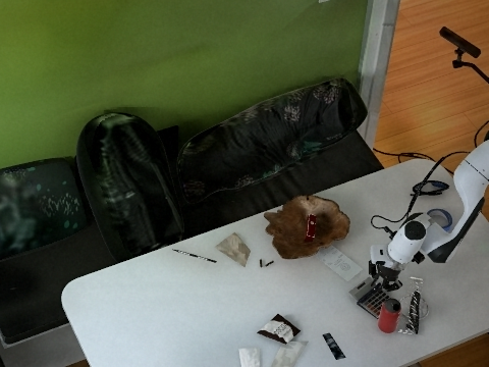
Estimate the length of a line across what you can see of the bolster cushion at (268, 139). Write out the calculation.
Actual size ≈ 27.2 cm
Endpoints: (252, 106), (283, 168)
Apparent size = sqrt((283 - 252)^2 + (168 - 106)^2) = 69 px
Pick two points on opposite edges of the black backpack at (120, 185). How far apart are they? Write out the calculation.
Actual size ≈ 32.1 cm
Endpoints: (86, 196), (170, 169)
Apparent size = sqrt((170 - 86)^2 + (196 - 169)^2) = 88 px
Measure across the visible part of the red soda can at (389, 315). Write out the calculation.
Actual size ≈ 12.6 cm
Endpoints: (385, 333), (394, 298)
Apparent size = sqrt((394 - 385)^2 + (333 - 298)^2) = 36 px
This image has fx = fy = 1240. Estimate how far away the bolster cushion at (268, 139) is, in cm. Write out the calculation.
Distance = focal length * actual size / apparent size = 1240 * 27.2 / 69 = 488.8 cm
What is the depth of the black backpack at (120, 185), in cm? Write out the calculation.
Distance = focal length * actual size / apparent size = 1240 * 32.1 / 88 = 452.3 cm
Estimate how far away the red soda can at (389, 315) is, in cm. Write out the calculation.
Distance = focal length * actual size / apparent size = 1240 * 12.6 / 36 = 434.0 cm
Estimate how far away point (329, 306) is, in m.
4.20
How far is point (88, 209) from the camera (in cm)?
475.2
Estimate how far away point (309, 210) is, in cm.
443.1
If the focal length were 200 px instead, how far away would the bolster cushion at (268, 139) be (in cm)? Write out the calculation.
Distance = focal length * actual size / apparent size = 200 * 27.2 / 69 = 78.8 cm
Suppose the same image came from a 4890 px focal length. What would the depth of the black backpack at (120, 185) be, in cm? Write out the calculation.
Distance = focal length * actual size / apparent size = 4890 * 32.1 / 88 = 1783.7 cm
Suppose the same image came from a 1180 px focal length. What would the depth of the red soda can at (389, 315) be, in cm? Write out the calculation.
Distance = focal length * actual size / apparent size = 1180 * 12.6 / 36 = 413.0 cm
